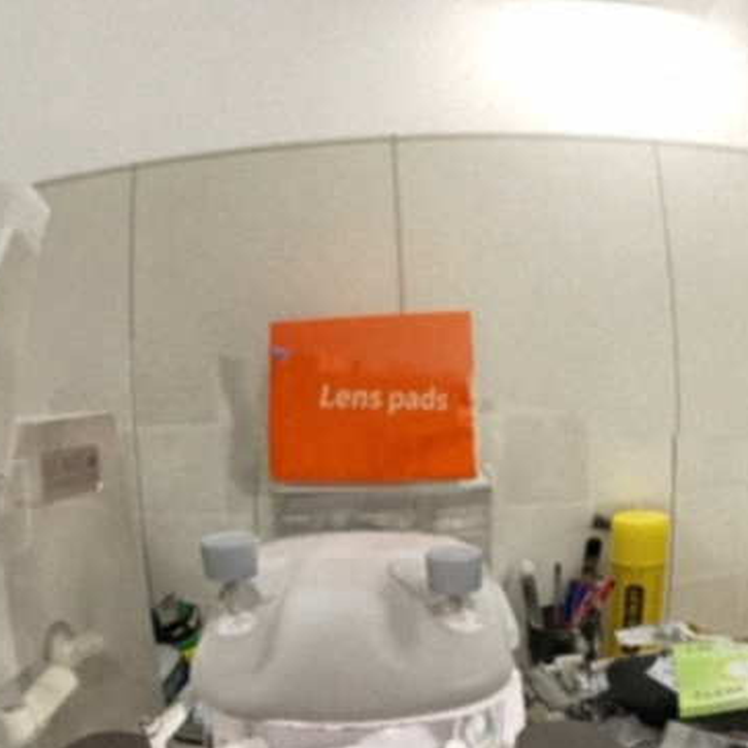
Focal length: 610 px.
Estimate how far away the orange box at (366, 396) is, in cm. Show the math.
Real size ≈ 19.1 cm
Edge pixels: (267, 396), (476, 396)
Size in pixels = 476 - 267 = 209 px
Depth = focal length · real size / size in pixels = 610 · 19.1 / 209 = 55.7 cm
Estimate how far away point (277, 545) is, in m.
0.357
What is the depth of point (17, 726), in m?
0.249
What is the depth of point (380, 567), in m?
0.310
